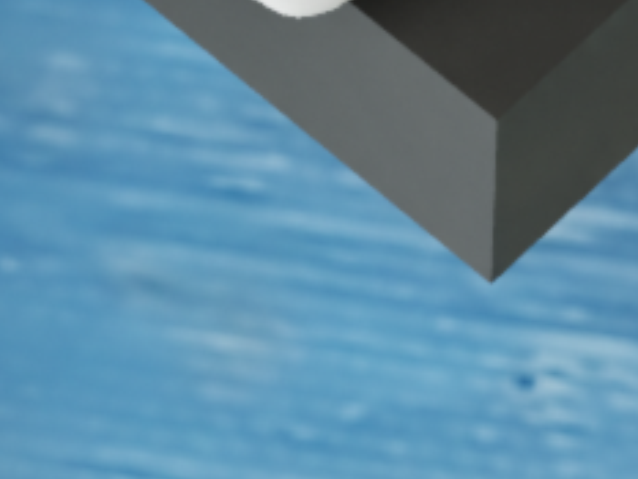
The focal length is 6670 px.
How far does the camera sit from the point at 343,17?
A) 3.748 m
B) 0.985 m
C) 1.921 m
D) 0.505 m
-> D
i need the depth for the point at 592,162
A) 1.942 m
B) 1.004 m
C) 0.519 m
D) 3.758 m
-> C
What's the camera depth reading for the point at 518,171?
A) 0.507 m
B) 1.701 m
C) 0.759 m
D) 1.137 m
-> A
